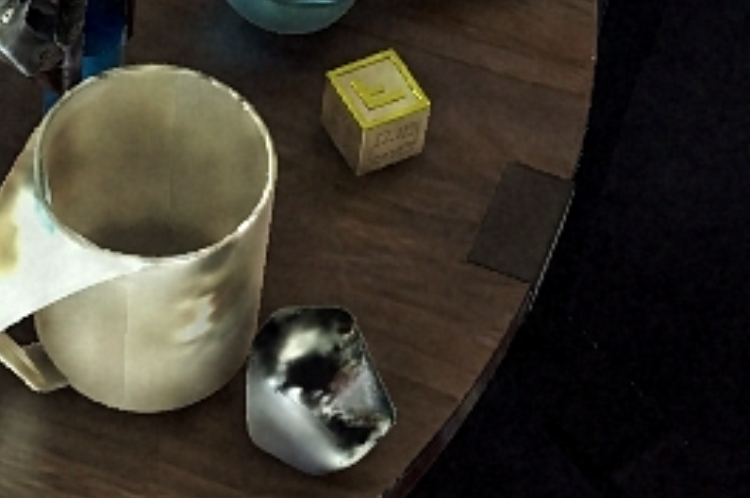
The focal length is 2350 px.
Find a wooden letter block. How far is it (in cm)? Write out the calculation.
Position in the image: (386, 108)
Edges: (355, 62), (395, 160)
Size in pixels = √((395 − 355)² + (160 − 62)²) = 106 px
True size ≈ 4.1 cm
Distance = focal length × true size ÷ size in pixels = 2350 × 4.1 ÷ 106 = 90.9 cm
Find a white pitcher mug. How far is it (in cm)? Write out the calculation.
Position in the image: (165, 207)
Edges: (67, 384), (219, 82)
Size in pixels = √((219 − 67)² + (384 − 82)²) = 338 px
True size ≈ 12.0 cm
Distance = focal length × true size ÷ size in pixels = 2350 × 12.0 ÷ 338 = 83.4 cm
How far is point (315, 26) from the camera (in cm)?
90.3
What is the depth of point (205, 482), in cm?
81.1
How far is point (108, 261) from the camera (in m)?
0.739
